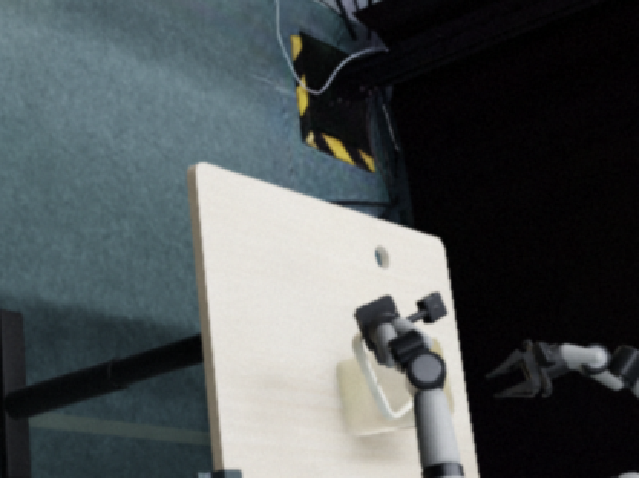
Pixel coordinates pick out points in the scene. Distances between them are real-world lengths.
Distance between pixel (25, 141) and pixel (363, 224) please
That's roughly 0.76 metres.
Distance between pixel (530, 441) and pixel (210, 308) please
That's roughly 1.60 metres.
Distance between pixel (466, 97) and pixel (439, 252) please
That's roughly 1.13 metres.
